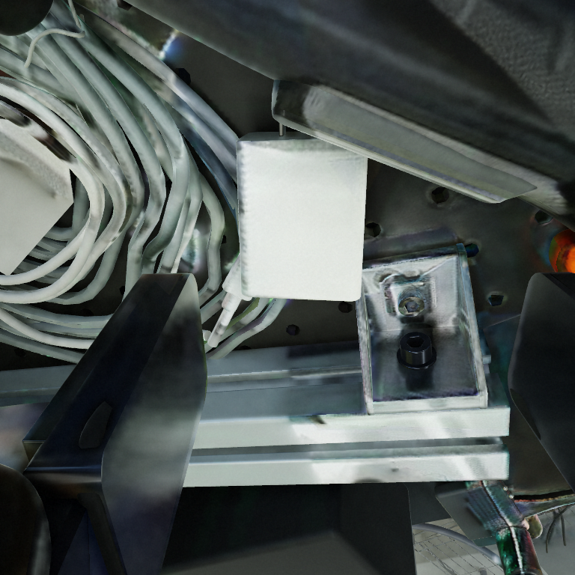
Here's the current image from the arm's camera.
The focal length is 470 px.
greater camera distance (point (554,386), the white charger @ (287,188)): white charger @ (287,188)
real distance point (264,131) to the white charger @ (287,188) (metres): 0.03
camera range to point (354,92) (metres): 0.10
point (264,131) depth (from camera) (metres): 0.15
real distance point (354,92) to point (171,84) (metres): 0.07
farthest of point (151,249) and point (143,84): point (151,249)
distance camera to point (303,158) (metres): 0.13
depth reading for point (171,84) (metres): 0.14
